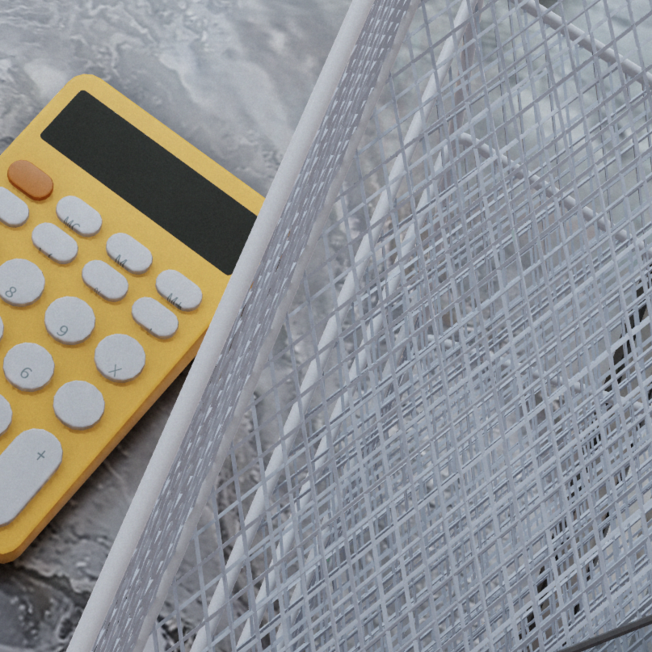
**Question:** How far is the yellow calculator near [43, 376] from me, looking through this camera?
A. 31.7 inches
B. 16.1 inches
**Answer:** A

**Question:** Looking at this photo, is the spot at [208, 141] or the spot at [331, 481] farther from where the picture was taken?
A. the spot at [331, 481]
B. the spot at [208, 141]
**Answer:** B

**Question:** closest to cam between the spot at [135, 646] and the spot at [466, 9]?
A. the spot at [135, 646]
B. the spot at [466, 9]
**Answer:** A

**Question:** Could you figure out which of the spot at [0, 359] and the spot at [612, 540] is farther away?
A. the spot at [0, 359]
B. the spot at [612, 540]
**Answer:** A

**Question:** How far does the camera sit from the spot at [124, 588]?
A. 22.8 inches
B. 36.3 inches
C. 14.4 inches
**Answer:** C

